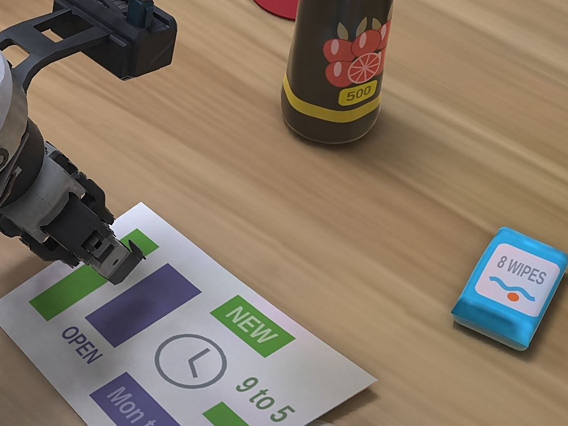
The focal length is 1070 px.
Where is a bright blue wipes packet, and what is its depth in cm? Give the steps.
Location: (495, 285)
Edge pixels: (474, 269), (548, 305)
Span in the image = sqrt((548 - 474)^2 + (305 - 269)^2) = 82 px
Actual span ≈ 4.9 cm
Distance = focal length * actual span / span in the image = 1070 * 4.9 / 82 = 63.9 cm
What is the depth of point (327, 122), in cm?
76.4
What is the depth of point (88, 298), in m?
0.661
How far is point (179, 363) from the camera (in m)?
0.629
